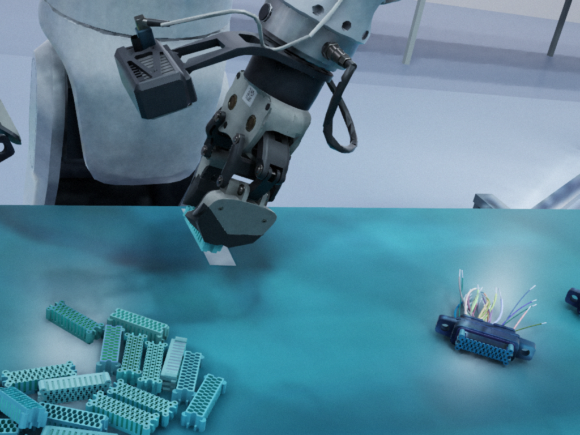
Q1. What's the camera depth reading for the teal insert block @ [72, 325] (inches)? Just the number.
A1. 23.1

Q2. Okay, the spot at [345, 13] versus the electrical connector @ [506, 348]: which one's closer to the camera?
A2. spot at [345, 13]

Q3. Distance of the spot at [358, 428] from the lens (inches)? Just the number.
A3. 21.7

Q4. I want to know how far the spot at [210, 132] is from the teal insert block @ [72, 325]. (Unit: inches) Just the number.
A4. 7.8

Q5. Which one's further back, the spot at [210, 132] or the spot at [129, 195]?
A5. spot at [129, 195]

Q6. What's the depth of the spot at [439, 281] in this frame (inches)? Just the number.
A6. 31.0

